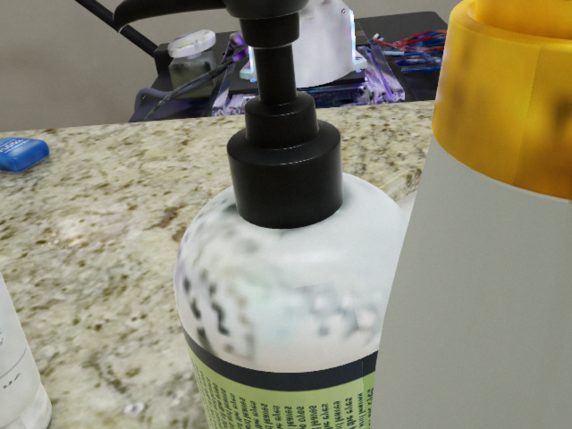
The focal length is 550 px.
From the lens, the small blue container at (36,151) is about 489 millimeters away.
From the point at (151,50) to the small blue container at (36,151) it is 701 millimeters.
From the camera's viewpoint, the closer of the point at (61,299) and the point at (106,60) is the point at (61,299).
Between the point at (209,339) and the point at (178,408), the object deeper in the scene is the point at (178,408).
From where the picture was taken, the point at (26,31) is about 1530 millimeters away.
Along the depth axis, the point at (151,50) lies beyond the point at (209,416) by 975 millimeters.
